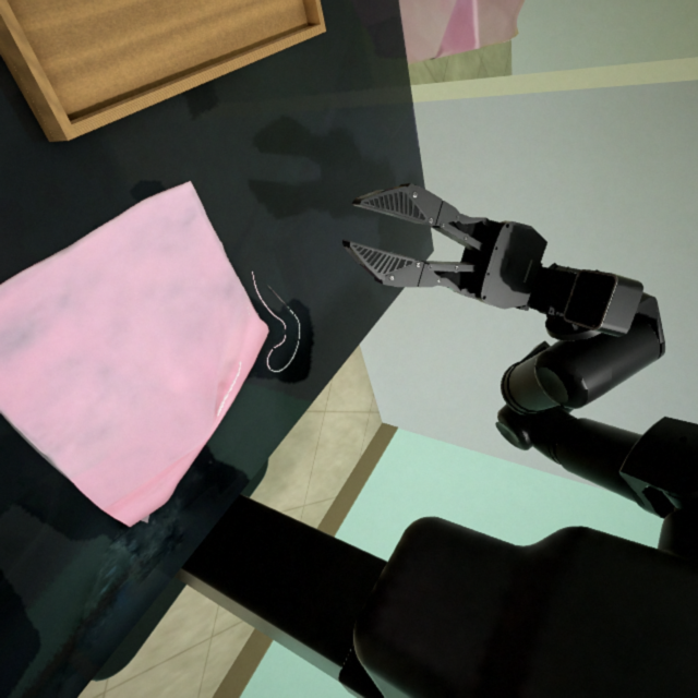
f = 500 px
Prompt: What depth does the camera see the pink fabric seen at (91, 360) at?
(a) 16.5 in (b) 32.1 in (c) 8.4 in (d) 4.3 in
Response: (a)

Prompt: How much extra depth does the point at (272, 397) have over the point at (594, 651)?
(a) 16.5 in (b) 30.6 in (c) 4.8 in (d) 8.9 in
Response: (d)

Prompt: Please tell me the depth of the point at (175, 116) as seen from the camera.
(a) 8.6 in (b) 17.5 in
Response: (b)

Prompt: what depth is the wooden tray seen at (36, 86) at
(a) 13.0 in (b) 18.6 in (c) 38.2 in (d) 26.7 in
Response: (a)

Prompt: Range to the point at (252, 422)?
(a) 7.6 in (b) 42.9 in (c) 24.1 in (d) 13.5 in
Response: (c)

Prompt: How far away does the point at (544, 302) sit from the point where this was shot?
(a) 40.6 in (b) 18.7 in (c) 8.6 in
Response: (b)

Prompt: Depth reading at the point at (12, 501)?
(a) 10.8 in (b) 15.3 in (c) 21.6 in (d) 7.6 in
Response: (b)

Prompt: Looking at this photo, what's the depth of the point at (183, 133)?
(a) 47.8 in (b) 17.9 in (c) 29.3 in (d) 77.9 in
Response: (b)

